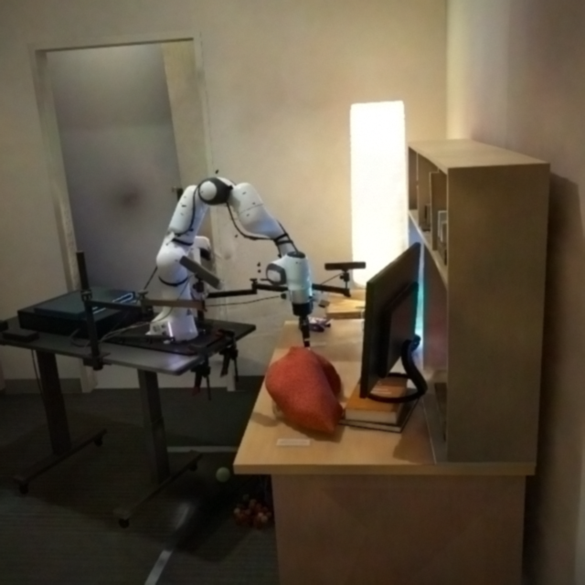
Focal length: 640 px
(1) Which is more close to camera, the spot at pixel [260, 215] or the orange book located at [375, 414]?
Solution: The orange book located at [375, 414].
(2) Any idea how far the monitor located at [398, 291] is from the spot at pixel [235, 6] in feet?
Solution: 7.2 feet.
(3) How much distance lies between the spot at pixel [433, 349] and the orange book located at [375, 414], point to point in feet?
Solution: 1.5 feet.
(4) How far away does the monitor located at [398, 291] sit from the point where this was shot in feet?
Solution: 6.2 feet.
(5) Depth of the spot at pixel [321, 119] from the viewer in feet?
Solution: 11.4 feet.
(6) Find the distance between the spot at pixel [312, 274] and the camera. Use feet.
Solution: 12.2 feet.
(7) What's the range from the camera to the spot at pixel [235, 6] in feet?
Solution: 11.0 feet.
